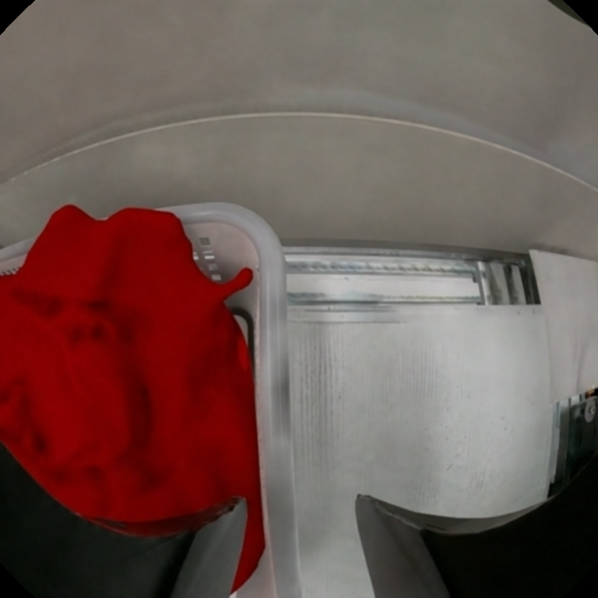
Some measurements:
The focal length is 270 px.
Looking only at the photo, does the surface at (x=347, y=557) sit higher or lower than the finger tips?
In the photo, the surface at (x=347, y=557) appears lower than the finger tips.

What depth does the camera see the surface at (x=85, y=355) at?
Looks like 4.5 inches.

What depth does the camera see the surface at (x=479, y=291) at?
Looks like 10.1 inches.

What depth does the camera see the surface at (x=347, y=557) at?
Looks like 6.7 inches.

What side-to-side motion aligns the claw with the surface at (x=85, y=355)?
Maybe 4.6 inches left.

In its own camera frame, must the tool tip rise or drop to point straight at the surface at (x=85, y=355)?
Go up to aim at the surface at (x=85, y=355).

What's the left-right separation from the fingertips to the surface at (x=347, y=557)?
1.7 inches right, more or less.

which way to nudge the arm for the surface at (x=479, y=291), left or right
Right.

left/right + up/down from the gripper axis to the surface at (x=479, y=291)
Move 7.7 inches right and 2.2 inches up.

